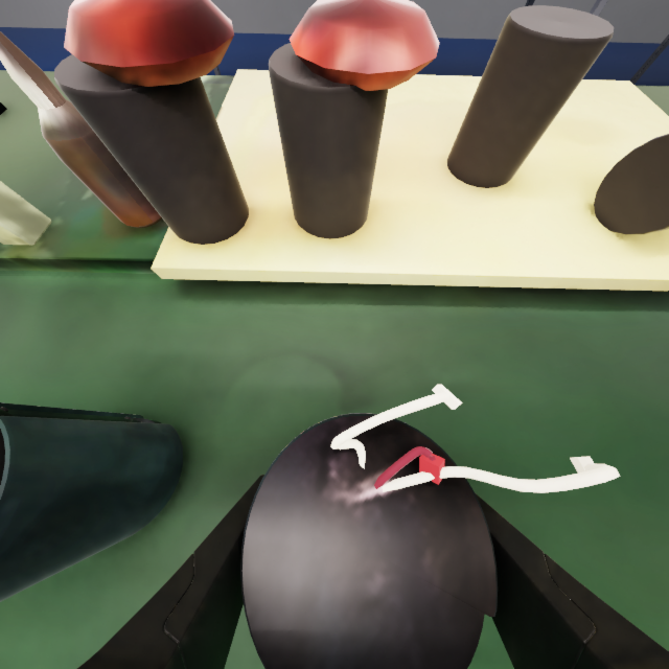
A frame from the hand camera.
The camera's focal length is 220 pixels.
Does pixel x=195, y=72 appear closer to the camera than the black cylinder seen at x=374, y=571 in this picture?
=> no
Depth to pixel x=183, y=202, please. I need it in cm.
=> roughly 16.5 cm
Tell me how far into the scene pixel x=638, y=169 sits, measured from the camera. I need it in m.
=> roughly 0.189 m
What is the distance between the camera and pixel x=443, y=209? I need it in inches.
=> roughly 8.8 in
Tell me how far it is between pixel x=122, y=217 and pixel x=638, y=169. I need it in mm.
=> roughly 467 mm
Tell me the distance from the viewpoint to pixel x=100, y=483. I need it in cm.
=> roughly 10.3 cm
